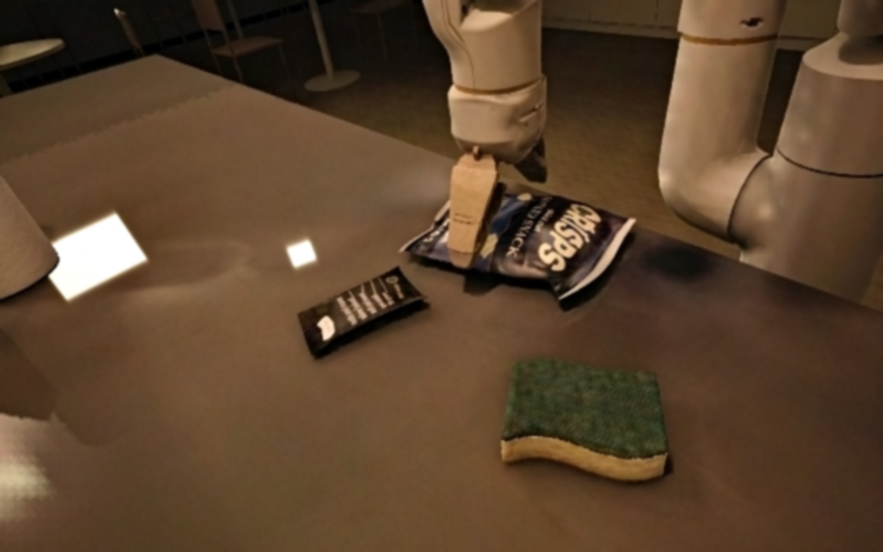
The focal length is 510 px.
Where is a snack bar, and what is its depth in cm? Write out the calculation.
Position in the image: (385, 293)
Edge pixels: (303, 334), (411, 283)
Apparent size = sqrt((411 - 303)^2 + (334 - 283)^2) = 119 px
Actual size: about 11.7 cm
Depth = focal length * actual size / apparent size = 510 * 11.7 / 119 = 50.1 cm
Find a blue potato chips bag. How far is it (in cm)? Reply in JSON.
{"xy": [515, 238], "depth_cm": 52.4}
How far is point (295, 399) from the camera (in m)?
0.436
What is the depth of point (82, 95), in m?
1.393
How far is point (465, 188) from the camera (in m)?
0.472
